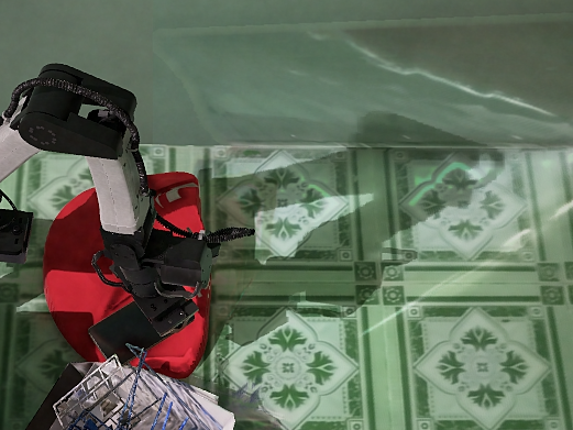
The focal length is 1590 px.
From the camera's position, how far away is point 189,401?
7.657 ft

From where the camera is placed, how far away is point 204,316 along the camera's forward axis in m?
2.43

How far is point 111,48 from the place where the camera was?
2457 mm

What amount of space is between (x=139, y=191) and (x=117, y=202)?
1.26 inches

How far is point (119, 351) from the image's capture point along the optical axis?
2403 millimetres

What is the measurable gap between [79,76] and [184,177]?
549mm

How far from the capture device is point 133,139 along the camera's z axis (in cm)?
197.4

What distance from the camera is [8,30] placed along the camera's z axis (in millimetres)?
2414

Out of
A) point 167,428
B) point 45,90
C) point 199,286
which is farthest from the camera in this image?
point 167,428

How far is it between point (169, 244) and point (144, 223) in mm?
56

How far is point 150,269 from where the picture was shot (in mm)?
2202

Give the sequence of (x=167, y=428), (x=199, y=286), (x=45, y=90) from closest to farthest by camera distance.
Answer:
1. (x=45, y=90)
2. (x=199, y=286)
3. (x=167, y=428)

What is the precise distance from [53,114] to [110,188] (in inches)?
6.11

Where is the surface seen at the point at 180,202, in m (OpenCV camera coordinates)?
(-0.162, -0.019, 2.451)

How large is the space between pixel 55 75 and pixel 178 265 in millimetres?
351

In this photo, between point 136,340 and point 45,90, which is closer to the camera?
point 45,90

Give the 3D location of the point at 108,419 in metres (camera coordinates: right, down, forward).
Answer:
(-0.255, 0.293, 2.284)

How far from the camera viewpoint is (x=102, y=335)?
7.908 feet

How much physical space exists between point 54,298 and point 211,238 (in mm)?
369

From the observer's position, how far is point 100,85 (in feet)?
6.49

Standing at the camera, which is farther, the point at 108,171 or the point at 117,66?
the point at 117,66

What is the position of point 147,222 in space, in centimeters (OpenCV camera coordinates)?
(-18.7, 1.0, 214.7)
